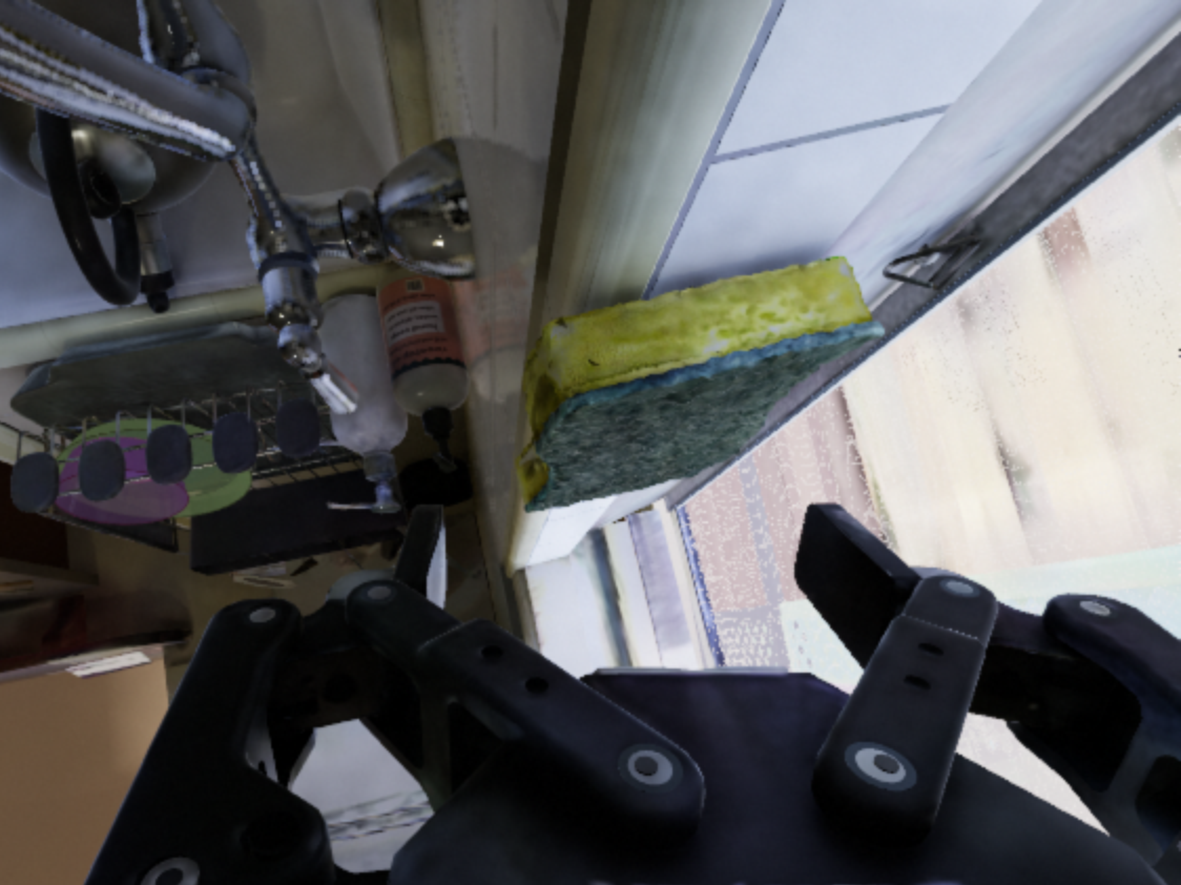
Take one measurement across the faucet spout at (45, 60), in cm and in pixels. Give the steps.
Real size: about 2.3 cm
Edge pixels: (30, 104), (62, 17)
Size in pixels = sqrt((62 - 30)^2 + (104 - 17)^2) = 93 px
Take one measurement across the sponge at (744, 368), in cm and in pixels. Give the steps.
Real size: about 7.8 cm
Edge pixels: (529, 420), (880, 337)
Size in pixels = sqrt((880 - 529)^2 + (420 - 337)^2) = 361 px
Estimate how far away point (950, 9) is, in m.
0.088
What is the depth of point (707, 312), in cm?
14.3
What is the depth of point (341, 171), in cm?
59.7
